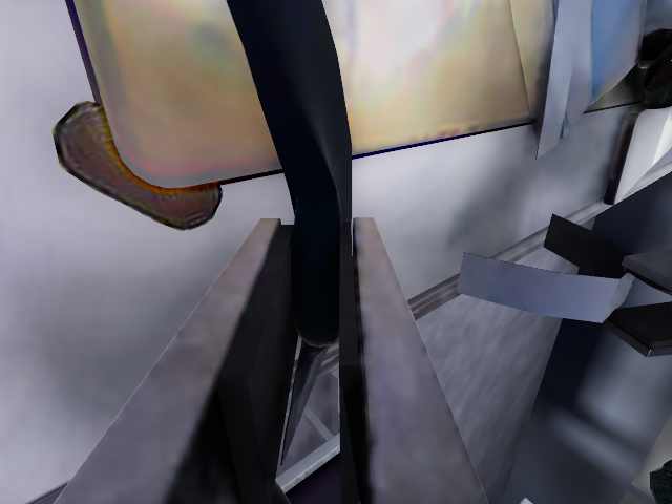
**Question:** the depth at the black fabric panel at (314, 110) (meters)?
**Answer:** 0.080 metres

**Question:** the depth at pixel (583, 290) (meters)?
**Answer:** 0.153 metres

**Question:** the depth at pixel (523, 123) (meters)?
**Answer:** 0.200 metres

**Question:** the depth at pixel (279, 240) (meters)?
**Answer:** 0.064 metres

